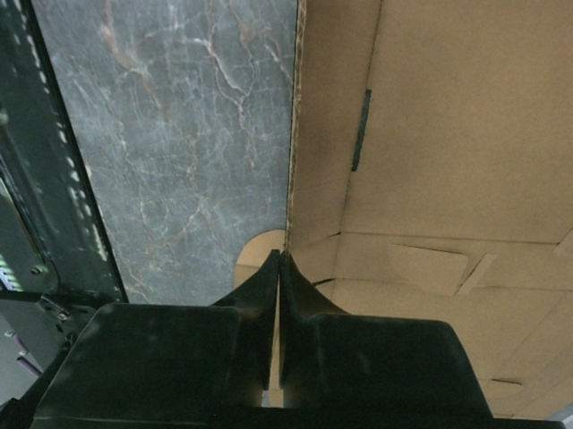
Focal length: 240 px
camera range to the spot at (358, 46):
14.6 centimeters.
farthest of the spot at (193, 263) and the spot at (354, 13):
The spot at (193, 263).
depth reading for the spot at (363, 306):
27.1 centimeters.
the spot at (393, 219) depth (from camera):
21.3 centimeters.
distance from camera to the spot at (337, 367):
3.0 centimeters.
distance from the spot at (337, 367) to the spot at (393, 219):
20.5 centimeters.
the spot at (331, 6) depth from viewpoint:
12.6 centimeters.
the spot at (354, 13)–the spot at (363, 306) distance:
26.4 centimeters.
